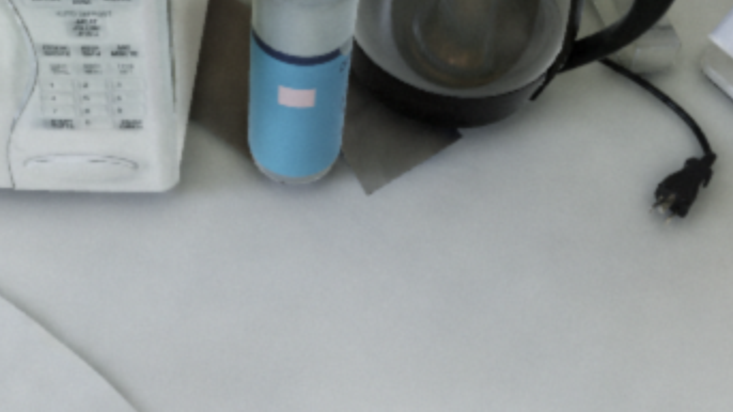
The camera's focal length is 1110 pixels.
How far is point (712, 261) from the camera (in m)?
0.75
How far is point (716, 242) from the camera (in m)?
0.76
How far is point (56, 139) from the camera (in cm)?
66.7
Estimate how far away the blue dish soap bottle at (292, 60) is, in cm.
67.7
